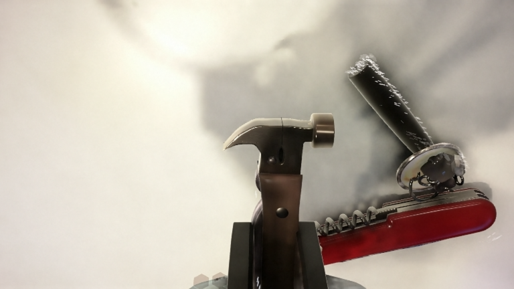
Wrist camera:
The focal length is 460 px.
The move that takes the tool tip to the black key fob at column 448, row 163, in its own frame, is 7.9 cm right, 0.4 cm up and 5.4 cm forward.
